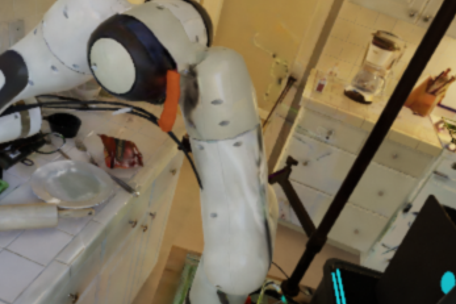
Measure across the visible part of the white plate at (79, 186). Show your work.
Physical span ~ 20.8 cm
Opposite edges: (30, 184), (113, 184)
Span in the image = 113 - 30 = 83 px
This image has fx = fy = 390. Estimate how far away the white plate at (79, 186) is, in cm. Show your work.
Depth = focal length * physical span / span in the image = 390 * 20.8 / 83 = 97.7 cm
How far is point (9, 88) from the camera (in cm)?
61.1
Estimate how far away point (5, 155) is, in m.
0.84
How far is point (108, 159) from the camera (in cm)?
118.4
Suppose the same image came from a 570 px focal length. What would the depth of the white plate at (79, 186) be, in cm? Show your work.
Depth = focal length * physical span / span in the image = 570 * 20.8 / 83 = 142.8 cm
